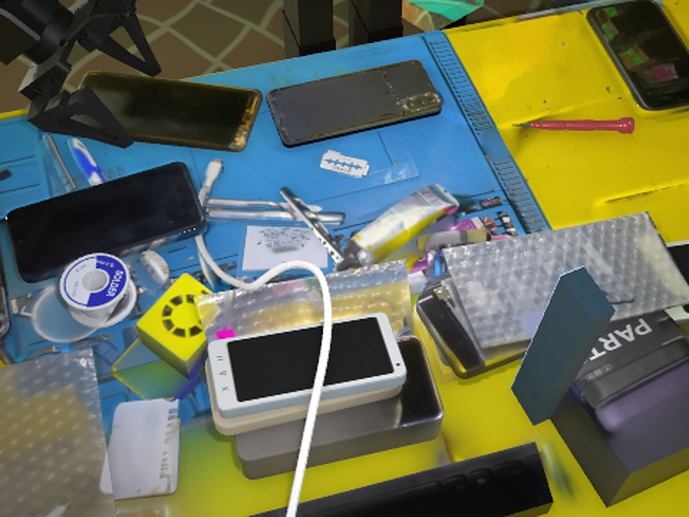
Could you check which is nearer to the camera, the black phone near (125, 221) or the white card near (145, 471)? Tell me briefly.
That's the white card.
Report the depth value at the solder wire spool near (108, 297). Answer in cm. Tell me briefly.
It's 71.9 centimetres away.
How do the spot at pixel (669, 328) and the red screwdriver near (623, 122) compare, which is closer to the camera? Tell me briefly.
The spot at pixel (669, 328) is closer to the camera.
Estimate the true distance between the white card near (145, 471) and the red screwdriver near (623, 122). Answer in cm. Tell me briefly.
I get 54.2 centimetres.
From this vantage point, how far off is the spot at pixel (508, 234) (cm)? Tell me briefly.
I'd estimate 79.1 centimetres.
How much greater is the camera distance to the spot at pixel (431, 270) than to the spot at pixel (355, 389) (cm)? Tell me briefly.
The gap is 12.7 centimetres.
How far away does the spot at pixel (106, 239) sit from the point where this was shot (cm)? Tell me briefly.
It's 76.4 centimetres away.
I need to know which of the spot at pixel (592, 410) and the spot at pixel (424, 240) is farther from the camera. Tell me briefly.
Looks like the spot at pixel (424, 240).
